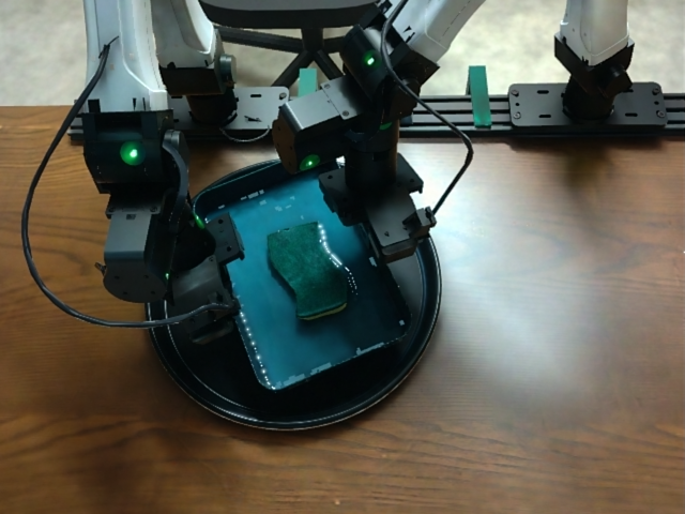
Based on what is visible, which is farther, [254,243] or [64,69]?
[64,69]

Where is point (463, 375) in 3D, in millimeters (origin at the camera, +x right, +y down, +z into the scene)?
(141, 137, 880)

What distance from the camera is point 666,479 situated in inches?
32.11

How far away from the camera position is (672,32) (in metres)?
2.034

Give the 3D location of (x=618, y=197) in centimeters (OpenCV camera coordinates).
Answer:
(35.4, -7.6, 97.4)

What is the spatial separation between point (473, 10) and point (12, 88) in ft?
5.741

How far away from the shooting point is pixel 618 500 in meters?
0.809

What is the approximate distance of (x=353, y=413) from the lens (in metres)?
0.846

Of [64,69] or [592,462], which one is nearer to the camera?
[592,462]

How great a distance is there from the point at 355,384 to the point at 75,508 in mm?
339

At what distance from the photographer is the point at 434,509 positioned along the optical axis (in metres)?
0.816

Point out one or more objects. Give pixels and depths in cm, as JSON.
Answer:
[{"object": "green sponge", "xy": [329, 285], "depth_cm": 87.7}]

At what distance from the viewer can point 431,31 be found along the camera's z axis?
2.181 ft

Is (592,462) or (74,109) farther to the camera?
(592,462)

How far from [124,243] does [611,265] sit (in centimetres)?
58.6

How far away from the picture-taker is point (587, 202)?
38.31 inches

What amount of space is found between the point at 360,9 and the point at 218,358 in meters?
0.879

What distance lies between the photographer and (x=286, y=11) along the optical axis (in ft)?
4.944
